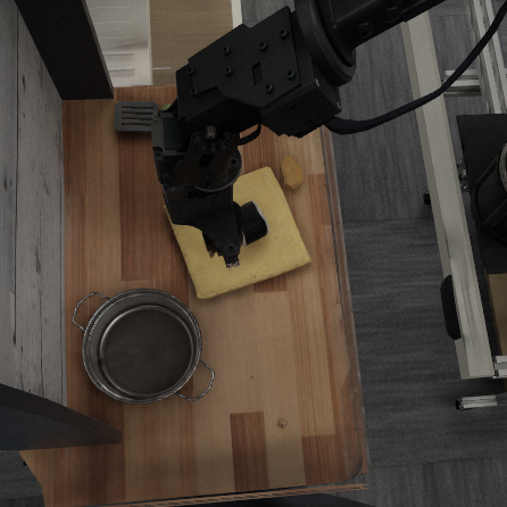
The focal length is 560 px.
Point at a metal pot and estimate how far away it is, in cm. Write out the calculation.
Position in the image: (149, 351)
Opposite edges: (81, 350), (202, 342)
Size in pixels = sqrt((202 - 81)^2 + (350 - 342)^2) = 121 px
Actual size: about 10.1 cm
Distance = focal length * actual size / size in pixels = 560 * 10.1 / 121 = 46.7 cm
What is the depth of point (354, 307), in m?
1.149
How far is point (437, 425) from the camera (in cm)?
110.3
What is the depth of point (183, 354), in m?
0.502
